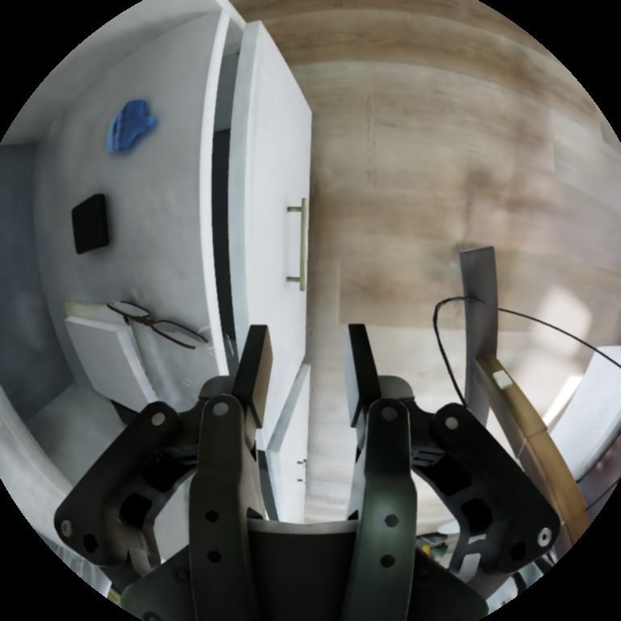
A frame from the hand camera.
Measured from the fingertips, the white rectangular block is 31 cm away.
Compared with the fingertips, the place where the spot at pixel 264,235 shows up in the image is higher.
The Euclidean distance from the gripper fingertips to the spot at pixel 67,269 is 39 cm.
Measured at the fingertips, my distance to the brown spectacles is 11 cm.
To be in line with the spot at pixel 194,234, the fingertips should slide 9 cm left.
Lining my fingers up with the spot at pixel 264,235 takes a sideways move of 5 cm left.
